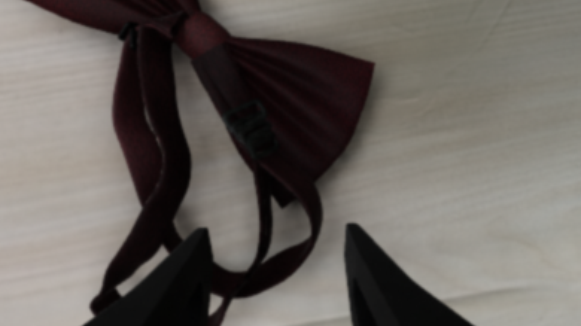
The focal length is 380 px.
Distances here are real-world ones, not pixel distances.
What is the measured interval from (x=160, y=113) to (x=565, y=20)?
0.15 m

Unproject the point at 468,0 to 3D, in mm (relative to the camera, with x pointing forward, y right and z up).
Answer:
(135, 64, 59)

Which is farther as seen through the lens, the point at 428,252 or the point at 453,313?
the point at 428,252

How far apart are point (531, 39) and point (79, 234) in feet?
0.61

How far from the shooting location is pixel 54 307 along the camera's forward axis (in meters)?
0.15

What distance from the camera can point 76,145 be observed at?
0.14 meters

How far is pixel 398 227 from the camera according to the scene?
0.15 meters

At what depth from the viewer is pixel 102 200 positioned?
146 millimetres

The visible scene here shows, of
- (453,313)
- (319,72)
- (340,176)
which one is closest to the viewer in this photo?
(453,313)

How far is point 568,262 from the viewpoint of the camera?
151mm

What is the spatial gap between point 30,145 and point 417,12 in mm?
151

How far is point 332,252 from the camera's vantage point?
0.15m

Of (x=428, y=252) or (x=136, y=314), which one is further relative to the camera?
(x=428, y=252)

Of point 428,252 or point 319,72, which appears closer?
point 319,72

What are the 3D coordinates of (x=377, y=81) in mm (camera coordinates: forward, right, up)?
(139, 32, 30)

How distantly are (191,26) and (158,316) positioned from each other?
8.9 cm

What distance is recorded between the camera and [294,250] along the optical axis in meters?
0.14

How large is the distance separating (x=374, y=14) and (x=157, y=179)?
97 millimetres

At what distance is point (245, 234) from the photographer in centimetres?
14.9

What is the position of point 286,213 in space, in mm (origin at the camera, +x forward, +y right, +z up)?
(147, -1, -19)

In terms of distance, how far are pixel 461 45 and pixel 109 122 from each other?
0.436ft

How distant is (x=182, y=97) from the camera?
0.14 m

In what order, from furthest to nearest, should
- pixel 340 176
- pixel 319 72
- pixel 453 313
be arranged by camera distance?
1. pixel 340 176
2. pixel 319 72
3. pixel 453 313
